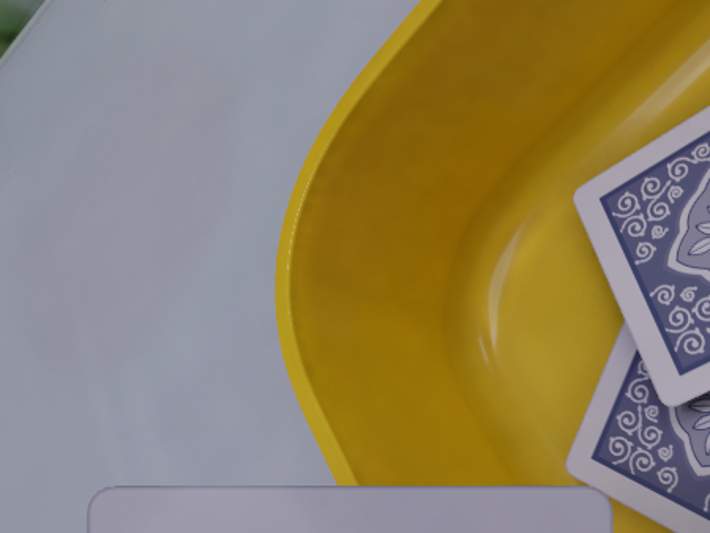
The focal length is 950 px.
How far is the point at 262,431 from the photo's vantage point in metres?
0.292

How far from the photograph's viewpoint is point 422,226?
0.231 m

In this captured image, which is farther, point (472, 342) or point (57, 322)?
point (57, 322)

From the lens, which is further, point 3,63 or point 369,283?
point 3,63

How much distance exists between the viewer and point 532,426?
226 millimetres

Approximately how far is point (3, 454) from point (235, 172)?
0.167 m

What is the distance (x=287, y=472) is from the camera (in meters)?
0.282

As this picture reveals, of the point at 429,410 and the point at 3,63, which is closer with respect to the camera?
the point at 429,410

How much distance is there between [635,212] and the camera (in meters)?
0.211

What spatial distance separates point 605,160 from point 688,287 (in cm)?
4.3

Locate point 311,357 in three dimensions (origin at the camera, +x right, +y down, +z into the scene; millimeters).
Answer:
(-9, 20, 204)

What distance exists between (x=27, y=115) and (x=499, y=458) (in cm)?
29.6

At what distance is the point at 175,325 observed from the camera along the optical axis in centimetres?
33.0

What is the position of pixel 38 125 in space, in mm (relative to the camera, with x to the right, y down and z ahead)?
(-139, -62, 418)

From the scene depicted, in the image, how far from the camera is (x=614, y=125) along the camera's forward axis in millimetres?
226

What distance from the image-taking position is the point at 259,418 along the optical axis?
0.294 metres

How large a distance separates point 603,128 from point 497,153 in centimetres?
2.5

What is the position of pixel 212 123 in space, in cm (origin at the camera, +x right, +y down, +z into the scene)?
(-5.0, -5.0, 33.7)

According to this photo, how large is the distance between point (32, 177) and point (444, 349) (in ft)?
0.817

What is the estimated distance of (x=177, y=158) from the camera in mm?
347

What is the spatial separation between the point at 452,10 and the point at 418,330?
76mm

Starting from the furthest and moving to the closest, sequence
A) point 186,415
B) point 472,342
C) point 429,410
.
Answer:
point 186,415, point 472,342, point 429,410

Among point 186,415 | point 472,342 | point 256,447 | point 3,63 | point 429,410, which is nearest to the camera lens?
point 429,410
